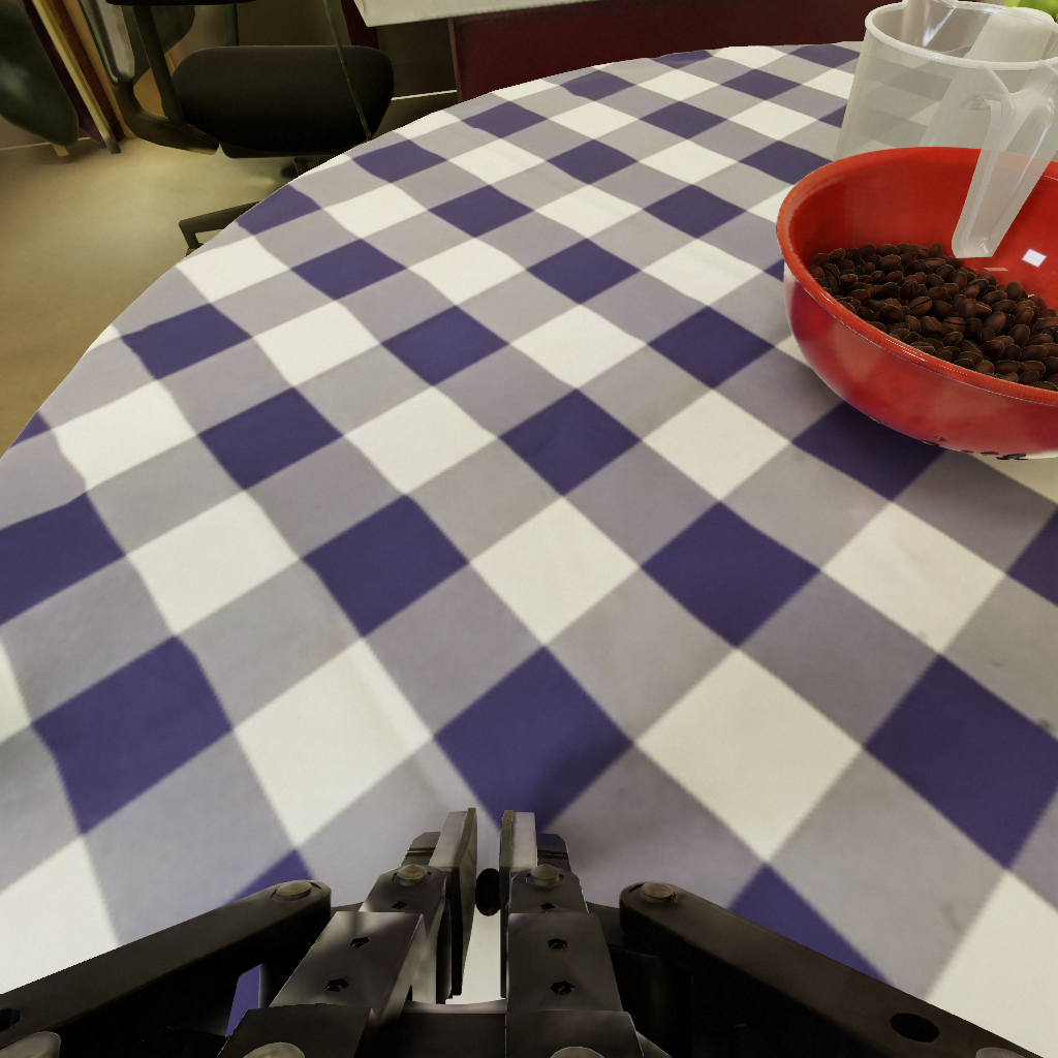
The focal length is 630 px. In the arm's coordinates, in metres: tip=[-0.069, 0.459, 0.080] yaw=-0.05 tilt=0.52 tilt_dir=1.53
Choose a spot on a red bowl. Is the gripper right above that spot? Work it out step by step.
Red bowl: at (875, 180)
Going straight down, the gripper lands at: (493, 862)
Gap right in the image ≈ 0.159 m
Gap up in the image ≈ 0.254 m
Image right, in the arm's axes = (cos(yaw), sin(yaw)) = (cos(-0.05), sin(-0.05)) = (0.999, -0.050)
Image up, in the arm's axes = (-sin(yaw), cos(yaw)) = (0.050, 0.999)
Move = gap right × image right + gap up × image up = 0.159 × (0.999, -0.050) + 0.254 × (0.050, 0.999) = (0.172, 0.246) m
Goal = tip + move = (-0.069, 0.459) + (0.172, 0.246) = (0.103, 0.705) m
Length of the move = √(0.172² + 0.246²) = 0.300 m
Lined up (within 0.02 m)? 0.300 ≥ 0.02, so no
